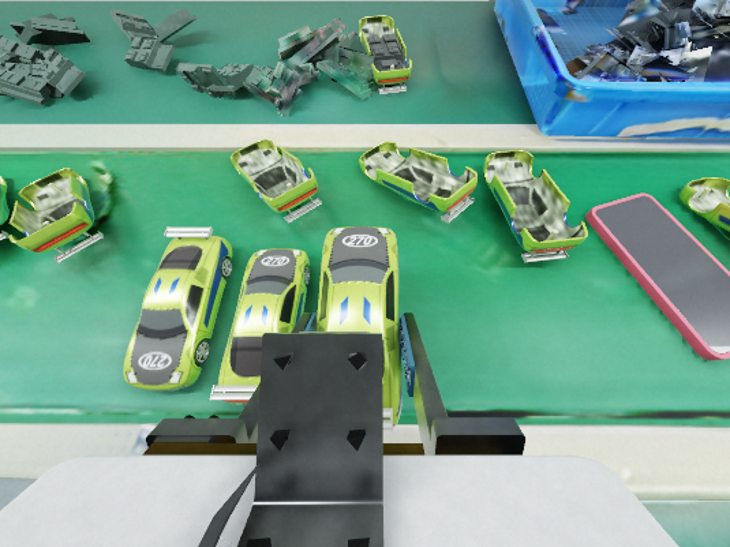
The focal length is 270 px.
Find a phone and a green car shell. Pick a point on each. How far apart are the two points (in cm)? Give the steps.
Phone: pixel (654, 257), depth ≈ 26.6 cm
Green car shell: pixel (291, 188), depth ≈ 25.9 cm
Offset across the image ≈ 36.5 cm
Depth offset = 26.6 − 25.9 = 0.7 cm
Straight-line distance = √(offset across the image² + depth offset²) = √(36.5² + 0.7²) = 36.5 cm
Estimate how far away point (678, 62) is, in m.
0.317
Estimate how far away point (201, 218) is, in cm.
30.0
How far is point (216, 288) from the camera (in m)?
0.244
